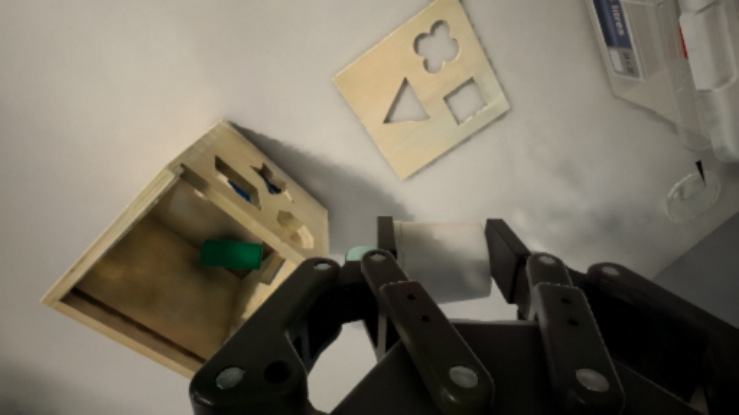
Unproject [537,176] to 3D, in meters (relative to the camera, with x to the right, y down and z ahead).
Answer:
(0.192, -0.035, 0.410)

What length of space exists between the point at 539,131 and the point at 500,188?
72 mm

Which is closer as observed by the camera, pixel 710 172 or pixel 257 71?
pixel 257 71

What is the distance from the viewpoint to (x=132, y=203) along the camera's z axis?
22.3cm

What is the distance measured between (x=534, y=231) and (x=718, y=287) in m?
0.231

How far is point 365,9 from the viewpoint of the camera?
0.318 meters

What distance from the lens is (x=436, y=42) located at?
33.7cm

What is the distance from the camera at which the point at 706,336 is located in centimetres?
8.9

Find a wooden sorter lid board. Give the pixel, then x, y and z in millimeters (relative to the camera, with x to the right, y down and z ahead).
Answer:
(365, 97), at (-3, -106, 346)

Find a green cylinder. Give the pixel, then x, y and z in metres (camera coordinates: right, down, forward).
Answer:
(224, 250), at (-0.149, 0.044, 0.369)

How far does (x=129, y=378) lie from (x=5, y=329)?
0.473 feet

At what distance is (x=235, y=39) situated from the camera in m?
0.316

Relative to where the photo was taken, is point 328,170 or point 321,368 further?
point 321,368

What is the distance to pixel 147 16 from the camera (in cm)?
30.2

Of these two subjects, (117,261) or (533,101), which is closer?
(117,261)

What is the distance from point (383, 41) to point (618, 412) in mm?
324

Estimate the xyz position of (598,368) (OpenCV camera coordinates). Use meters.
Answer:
(0.047, 0.033, 0.073)

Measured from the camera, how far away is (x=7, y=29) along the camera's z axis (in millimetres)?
294

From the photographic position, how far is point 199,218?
376 mm
